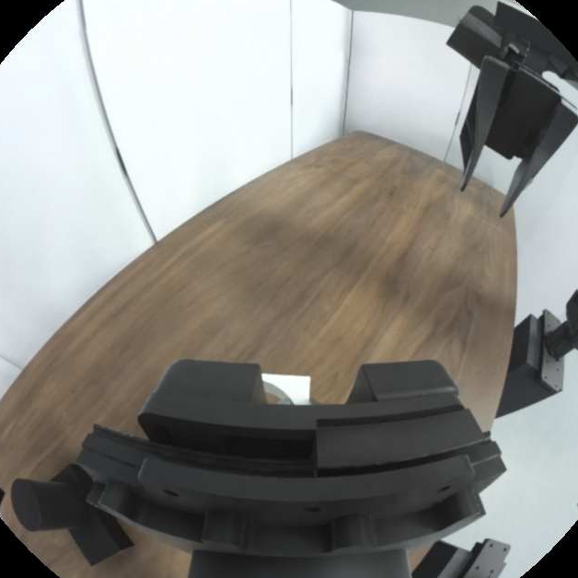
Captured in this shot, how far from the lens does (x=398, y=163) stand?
603 millimetres

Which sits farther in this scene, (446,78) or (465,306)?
(446,78)

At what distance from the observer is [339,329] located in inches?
12.12

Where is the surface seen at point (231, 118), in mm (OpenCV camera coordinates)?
(-108, -319, 391)

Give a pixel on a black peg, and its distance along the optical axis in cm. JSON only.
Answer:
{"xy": [75, 480], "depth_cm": 15.2}

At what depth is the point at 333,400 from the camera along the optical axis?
25.5cm

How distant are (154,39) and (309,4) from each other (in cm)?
39.9

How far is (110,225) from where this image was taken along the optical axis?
1.080ft

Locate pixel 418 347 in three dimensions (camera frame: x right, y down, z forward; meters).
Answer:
(0.165, 0.074, 0.289)

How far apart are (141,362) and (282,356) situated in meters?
0.183

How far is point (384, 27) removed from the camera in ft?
1.423

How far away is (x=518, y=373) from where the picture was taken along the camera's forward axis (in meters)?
0.353

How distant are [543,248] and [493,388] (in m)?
0.768

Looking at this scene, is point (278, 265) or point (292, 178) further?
point (292, 178)

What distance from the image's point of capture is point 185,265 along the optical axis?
0.375 metres

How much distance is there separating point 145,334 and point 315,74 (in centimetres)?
69.6

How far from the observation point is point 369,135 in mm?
737

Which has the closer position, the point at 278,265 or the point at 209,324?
the point at 209,324
